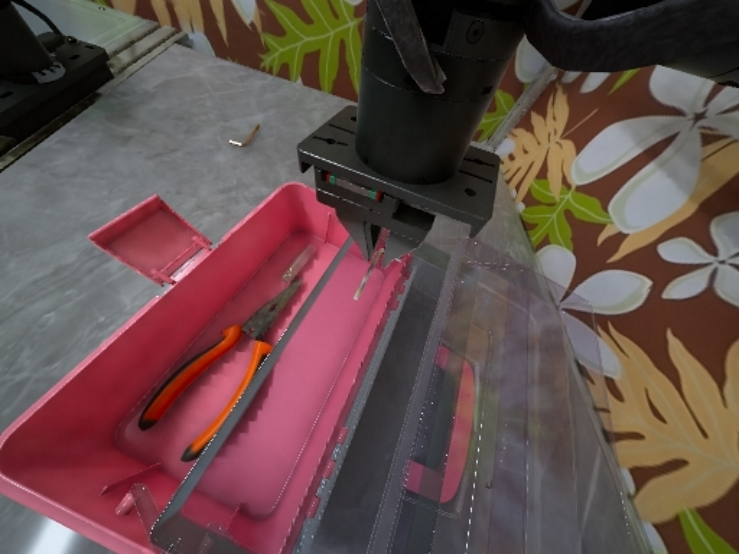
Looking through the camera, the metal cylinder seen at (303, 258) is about 26.4 centimeters away.
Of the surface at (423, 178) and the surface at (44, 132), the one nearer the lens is the surface at (423, 178).
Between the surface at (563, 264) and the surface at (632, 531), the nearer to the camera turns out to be the surface at (632, 531).
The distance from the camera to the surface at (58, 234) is 22.3 centimeters.
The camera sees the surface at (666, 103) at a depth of 29.2 centimeters.
